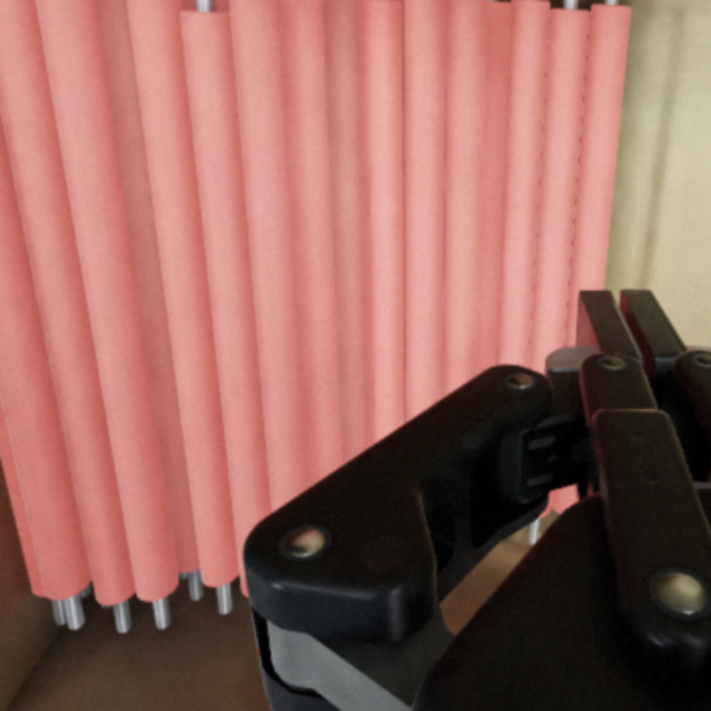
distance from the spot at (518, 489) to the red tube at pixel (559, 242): 15.1 centimeters.
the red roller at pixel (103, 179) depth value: 22.5 centimeters.
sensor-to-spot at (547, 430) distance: 11.7 centimeters.
